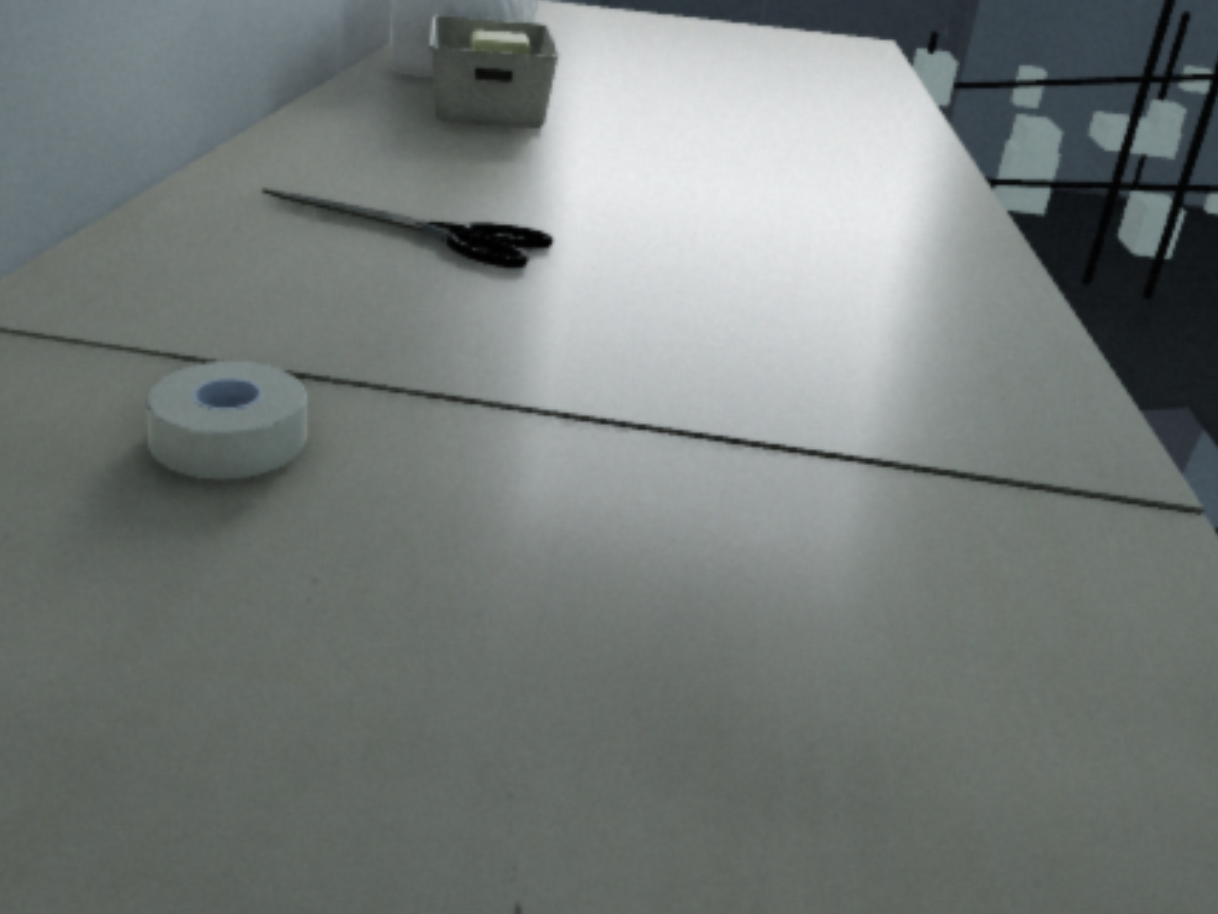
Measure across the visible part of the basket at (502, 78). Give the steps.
Real size ≈ 11.7 cm
Opposite edges: (433, 68), (554, 76)
Size in the image = √((554 - 433)² + (76 - 68)²) = 121 px
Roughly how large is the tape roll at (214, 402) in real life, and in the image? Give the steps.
Real size ≈ 7.2 cm
Opposite edges: (148, 419), (307, 419)
Size in the image = 307 - 148 = 159 px
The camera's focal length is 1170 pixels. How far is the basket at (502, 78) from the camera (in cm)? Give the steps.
Distance from the camera = focal length × real size / size in the image = 1170 × 11.7 / 121 = 113.1 cm
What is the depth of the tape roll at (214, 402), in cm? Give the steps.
Distance from the camera = focal length × real size / size in the image = 1170 × 7.2 / 159 = 53.0 cm
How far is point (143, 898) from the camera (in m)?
0.34
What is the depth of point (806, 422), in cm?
63.7
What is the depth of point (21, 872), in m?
0.34
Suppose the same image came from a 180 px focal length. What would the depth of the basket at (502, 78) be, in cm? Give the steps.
Distance from the camera = focal length × real size / size in the image = 180 × 11.7 / 121 = 17.4 cm
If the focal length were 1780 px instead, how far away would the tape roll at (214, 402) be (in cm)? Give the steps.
Distance from the camera = focal length × real size / size in the image = 1780 × 7.2 / 159 = 80.6 cm
